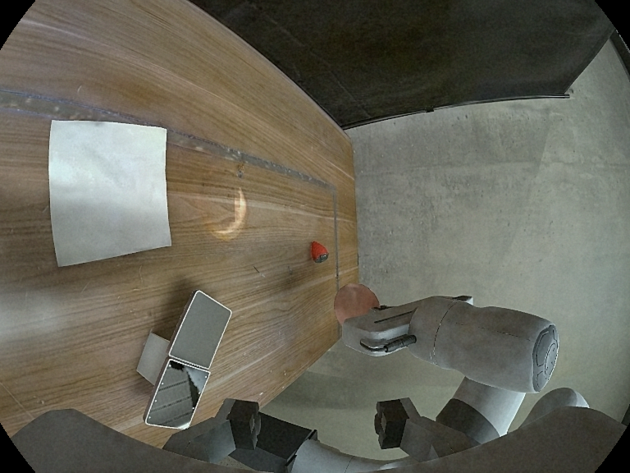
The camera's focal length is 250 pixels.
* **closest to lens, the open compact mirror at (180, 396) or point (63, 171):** point (63, 171)
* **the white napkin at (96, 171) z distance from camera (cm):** 18.8
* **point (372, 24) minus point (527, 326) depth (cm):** 21.4
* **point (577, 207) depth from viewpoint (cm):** 57.9
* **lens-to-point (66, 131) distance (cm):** 14.9
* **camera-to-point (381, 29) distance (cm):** 39.5
